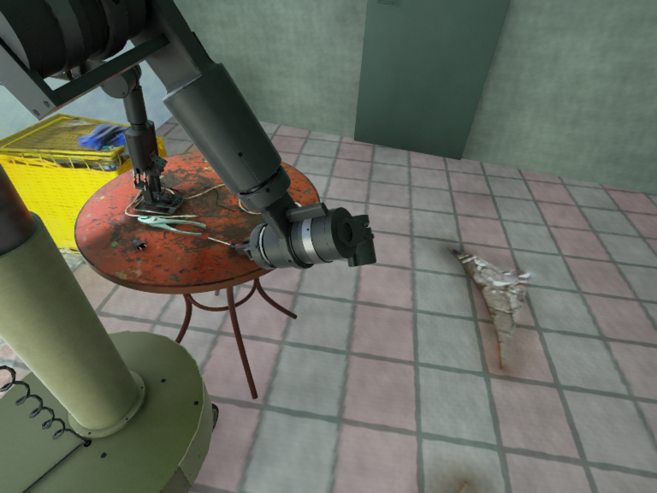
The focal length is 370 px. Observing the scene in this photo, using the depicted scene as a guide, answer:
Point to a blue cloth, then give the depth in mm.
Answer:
(107,139), 1495 mm

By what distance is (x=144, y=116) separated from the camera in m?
0.91

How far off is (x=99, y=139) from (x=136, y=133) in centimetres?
75.0

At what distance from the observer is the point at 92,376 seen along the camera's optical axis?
2.766ft

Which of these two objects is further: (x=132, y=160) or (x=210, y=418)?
(x=210, y=418)

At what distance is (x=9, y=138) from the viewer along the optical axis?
1.76 m

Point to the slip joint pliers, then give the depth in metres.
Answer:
(144, 220), 1.025 metres

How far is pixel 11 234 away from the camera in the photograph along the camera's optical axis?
0.60 meters

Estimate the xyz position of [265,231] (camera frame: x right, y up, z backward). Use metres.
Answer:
(-0.084, 0.020, -0.489)

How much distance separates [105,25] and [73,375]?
0.80 m

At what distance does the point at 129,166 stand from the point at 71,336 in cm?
109.2

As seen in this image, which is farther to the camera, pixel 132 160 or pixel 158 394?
pixel 158 394

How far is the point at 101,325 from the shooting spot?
85.6cm

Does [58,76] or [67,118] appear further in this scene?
[67,118]

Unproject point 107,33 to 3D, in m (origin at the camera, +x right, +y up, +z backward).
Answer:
(-0.173, 0.166, -0.286)

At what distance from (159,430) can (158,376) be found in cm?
16.6

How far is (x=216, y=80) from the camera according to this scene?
0.35 metres

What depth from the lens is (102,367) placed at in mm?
859

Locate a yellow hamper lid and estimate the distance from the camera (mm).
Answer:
(65,142), 1655 mm

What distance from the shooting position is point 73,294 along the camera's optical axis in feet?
2.43
